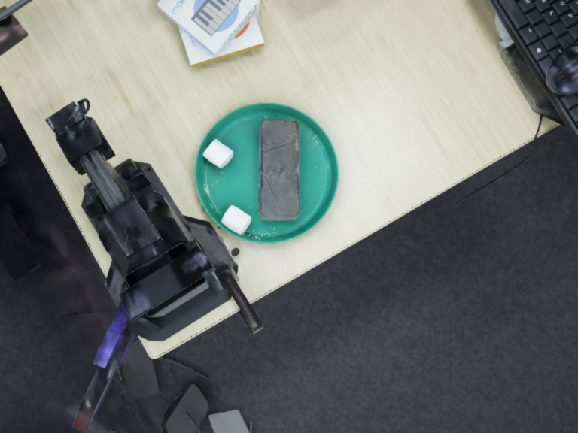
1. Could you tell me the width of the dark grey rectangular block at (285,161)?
5.0 centimetres
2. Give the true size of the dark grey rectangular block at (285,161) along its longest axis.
12.8 centimetres
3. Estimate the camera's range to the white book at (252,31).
94.0 centimetres
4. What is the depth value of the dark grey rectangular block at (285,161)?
90.7 centimetres
